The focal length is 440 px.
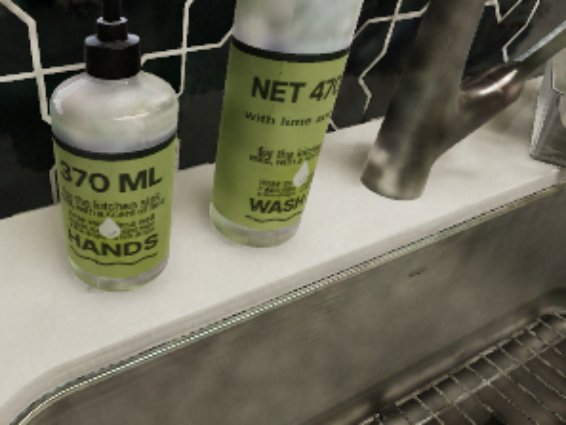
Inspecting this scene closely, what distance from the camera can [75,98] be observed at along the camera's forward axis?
188 mm

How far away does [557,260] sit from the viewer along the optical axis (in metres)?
0.62

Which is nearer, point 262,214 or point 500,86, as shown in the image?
point 262,214

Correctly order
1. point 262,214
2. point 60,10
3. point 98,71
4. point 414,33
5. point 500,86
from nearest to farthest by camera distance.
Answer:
1. point 98,71
2. point 60,10
3. point 262,214
4. point 500,86
5. point 414,33

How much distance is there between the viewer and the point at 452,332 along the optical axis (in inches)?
21.50

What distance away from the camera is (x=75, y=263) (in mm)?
243

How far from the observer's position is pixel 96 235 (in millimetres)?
222

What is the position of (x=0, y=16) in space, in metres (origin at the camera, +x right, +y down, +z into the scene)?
(-0.158, -0.113, 0.210)

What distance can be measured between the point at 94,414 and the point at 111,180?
14.4 centimetres

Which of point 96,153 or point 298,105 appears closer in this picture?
point 96,153

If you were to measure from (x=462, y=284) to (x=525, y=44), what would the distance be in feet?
1.00

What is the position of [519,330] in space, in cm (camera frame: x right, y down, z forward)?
(24.1, 13.3, 64.3)

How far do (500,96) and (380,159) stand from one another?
0.315 feet

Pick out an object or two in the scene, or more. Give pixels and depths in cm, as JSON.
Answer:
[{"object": "short green bottle", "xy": [98, 151], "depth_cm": 19.2}, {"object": "sink grid", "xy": [498, 422], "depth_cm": 52.9}, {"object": "tall green bottle", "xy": [296, 0], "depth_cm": 22.0}]

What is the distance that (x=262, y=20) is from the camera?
22.8 centimetres

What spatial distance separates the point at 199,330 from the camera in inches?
10.81

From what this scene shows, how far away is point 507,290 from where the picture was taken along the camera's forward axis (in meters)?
0.58

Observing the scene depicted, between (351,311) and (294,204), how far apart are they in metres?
0.12
